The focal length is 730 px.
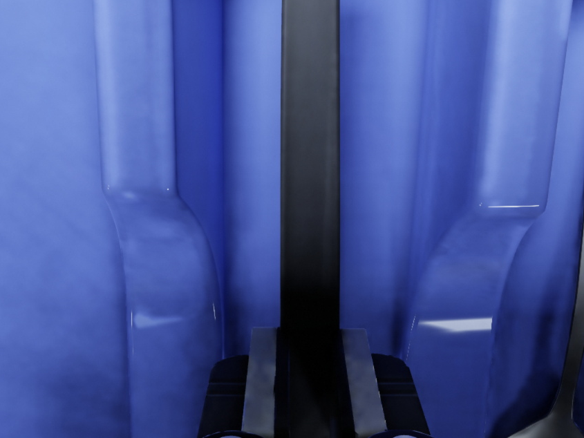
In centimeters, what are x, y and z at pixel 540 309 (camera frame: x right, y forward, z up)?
(6.3, 18.5, -2.3)

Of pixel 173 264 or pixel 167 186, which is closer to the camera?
pixel 167 186

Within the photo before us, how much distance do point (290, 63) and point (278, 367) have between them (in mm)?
49

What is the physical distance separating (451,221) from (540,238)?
1.75 inches

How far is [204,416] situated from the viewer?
11.4 centimetres

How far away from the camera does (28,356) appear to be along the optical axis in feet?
0.62

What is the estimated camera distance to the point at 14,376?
0.626 ft

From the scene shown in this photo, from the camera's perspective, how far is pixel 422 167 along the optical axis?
167 millimetres

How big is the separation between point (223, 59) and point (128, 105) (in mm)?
44

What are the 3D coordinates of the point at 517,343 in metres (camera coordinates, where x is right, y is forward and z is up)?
(0.057, 0.187, -0.032)

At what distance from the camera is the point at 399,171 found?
17.5 centimetres

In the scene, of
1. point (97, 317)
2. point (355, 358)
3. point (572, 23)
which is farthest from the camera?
point (97, 317)

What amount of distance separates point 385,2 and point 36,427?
14.0cm

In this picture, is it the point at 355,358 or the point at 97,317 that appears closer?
the point at 355,358

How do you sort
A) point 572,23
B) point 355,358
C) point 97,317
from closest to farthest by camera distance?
point 355,358
point 572,23
point 97,317

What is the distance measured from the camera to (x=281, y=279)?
0.13m

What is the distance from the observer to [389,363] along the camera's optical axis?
130 mm

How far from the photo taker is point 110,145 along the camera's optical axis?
0.424ft

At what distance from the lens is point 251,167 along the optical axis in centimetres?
17.5

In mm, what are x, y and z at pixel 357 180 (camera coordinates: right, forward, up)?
(16, 176, 9)

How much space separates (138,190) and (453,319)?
8.6 centimetres

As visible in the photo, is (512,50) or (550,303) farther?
(550,303)

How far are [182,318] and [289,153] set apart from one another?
0.07 metres
